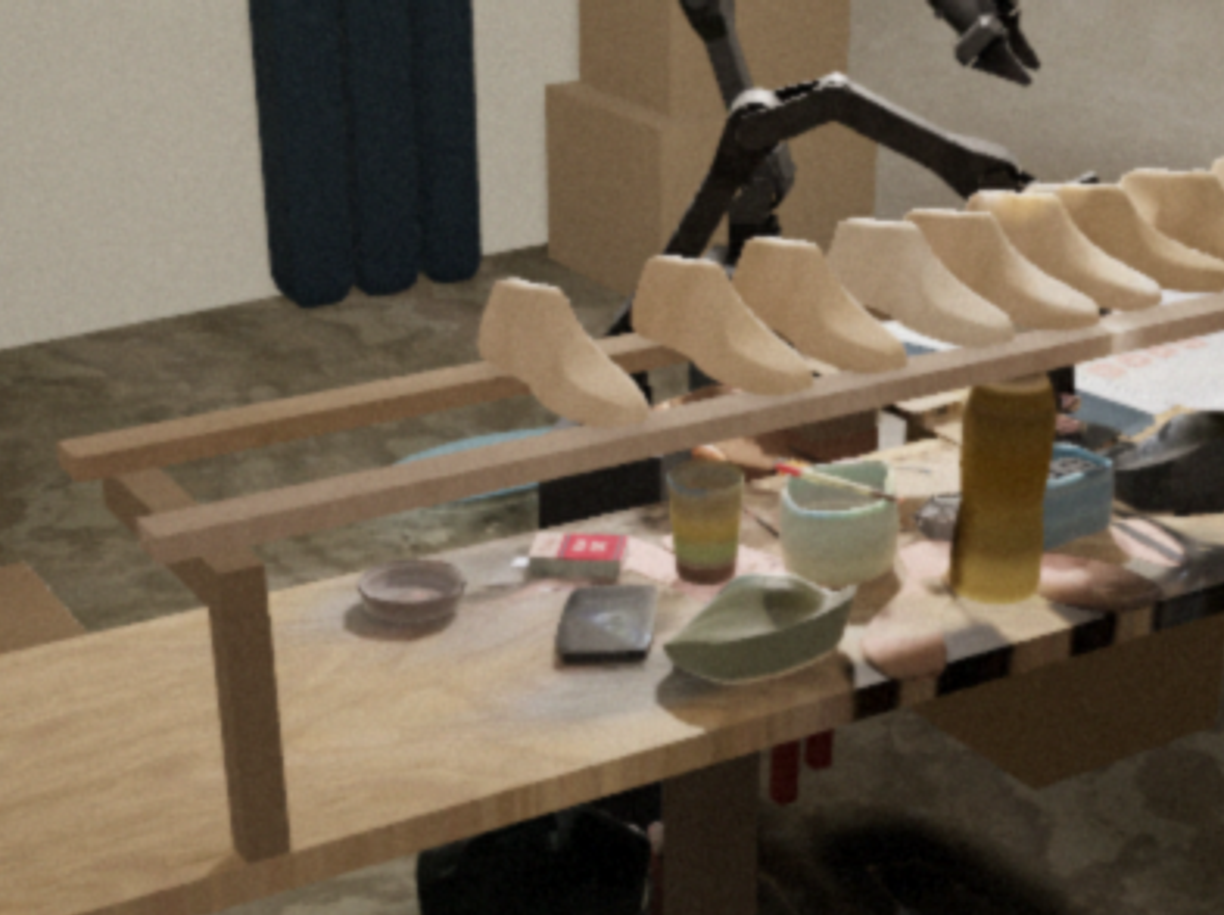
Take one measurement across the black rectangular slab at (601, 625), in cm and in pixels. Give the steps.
Physical size ~ 8.9 cm
Edge pixels: (558, 625), (657, 625)
Size in pixels = 657 - 558 = 99 px
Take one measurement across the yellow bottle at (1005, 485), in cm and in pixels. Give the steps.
Physical size ~ 7.7 cm
Edge pixels: (959, 481), (1045, 490)
Size in pixels = sqrt((1045 - 959)**2 + (490 - 481)**2) = 86 px
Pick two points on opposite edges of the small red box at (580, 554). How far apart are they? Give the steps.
Physical size ~ 9.5 cm
Edge pixels: (529, 553), (628, 556)
Size in pixels = sqrt((628 - 529)**2 + (556 - 553)**2) = 99 px
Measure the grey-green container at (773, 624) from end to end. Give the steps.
Physical size ~ 14.4 cm
Edge pixels: (682, 628), (844, 628)
Size in pixels = 844 - 682 = 162 px
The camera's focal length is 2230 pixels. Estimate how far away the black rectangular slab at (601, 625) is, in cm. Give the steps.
Distance from the camera = focal length * physical size / size in pixels = 2230 * 8.9 / 99 = 200.5 cm
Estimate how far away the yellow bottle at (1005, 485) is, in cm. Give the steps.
Distance from the camera = focal length * physical size / size in pixels = 2230 * 7.7 / 86 = 199.7 cm
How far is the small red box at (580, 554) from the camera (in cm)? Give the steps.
Distance from the camera = focal length * physical size / size in pixels = 2230 * 9.5 / 99 = 214.0 cm
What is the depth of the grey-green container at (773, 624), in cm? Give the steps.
Distance from the camera = focal length * physical size / size in pixels = 2230 * 14.4 / 162 = 198.2 cm
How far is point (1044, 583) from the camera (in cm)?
209.5
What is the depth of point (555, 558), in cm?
210.8
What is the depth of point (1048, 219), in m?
2.041
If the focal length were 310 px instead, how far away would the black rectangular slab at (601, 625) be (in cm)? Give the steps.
Distance from the camera = focal length * physical size / size in pixels = 310 * 8.9 / 99 = 27.9 cm
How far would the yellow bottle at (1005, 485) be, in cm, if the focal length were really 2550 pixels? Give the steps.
Distance from the camera = focal length * physical size / size in pixels = 2550 * 7.7 / 86 = 228.3 cm
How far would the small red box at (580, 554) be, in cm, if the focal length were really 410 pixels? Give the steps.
Distance from the camera = focal length * physical size / size in pixels = 410 * 9.5 / 99 = 39.3 cm
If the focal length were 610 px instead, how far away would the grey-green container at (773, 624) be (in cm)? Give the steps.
Distance from the camera = focal length * physical size / size in pixels = 610 * 14.4 / 162 = 54.2 cm
